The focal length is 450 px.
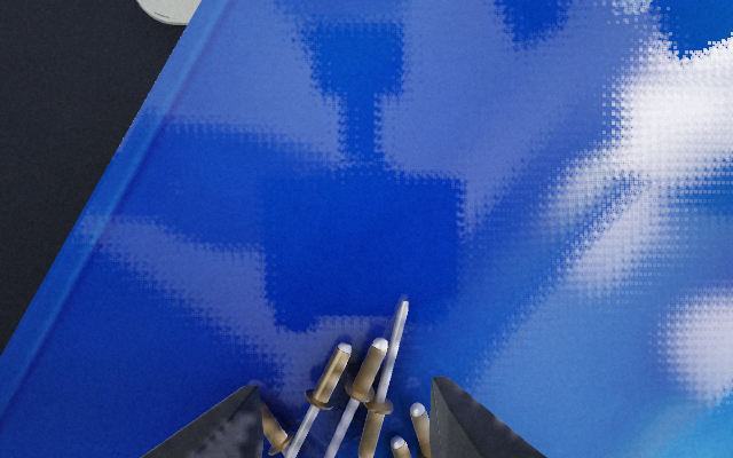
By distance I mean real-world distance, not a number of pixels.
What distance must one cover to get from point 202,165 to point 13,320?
1088 mm

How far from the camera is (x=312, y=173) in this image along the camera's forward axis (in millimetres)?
99

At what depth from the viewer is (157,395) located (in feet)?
0.372

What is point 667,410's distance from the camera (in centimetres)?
11.4

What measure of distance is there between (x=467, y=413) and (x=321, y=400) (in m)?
0.052

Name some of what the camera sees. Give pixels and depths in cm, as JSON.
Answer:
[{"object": "loose rivet", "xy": [335, 365], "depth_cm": 10.5}]

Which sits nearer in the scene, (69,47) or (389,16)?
(389,16)

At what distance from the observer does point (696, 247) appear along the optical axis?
10.3 cm

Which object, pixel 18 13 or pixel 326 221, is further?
pixel 18 13

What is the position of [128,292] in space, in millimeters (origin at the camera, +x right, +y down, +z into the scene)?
(-57, 15, 107)

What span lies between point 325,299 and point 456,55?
62mm

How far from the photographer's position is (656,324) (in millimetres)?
108

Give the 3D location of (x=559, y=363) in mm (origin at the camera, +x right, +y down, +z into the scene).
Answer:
(48, 33, 111)

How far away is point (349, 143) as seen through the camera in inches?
3.85

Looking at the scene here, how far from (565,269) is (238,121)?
0.267 feet

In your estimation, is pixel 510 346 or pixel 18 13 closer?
pixel 510 346

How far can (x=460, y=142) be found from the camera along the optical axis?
0.320ft

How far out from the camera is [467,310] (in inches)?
4.22
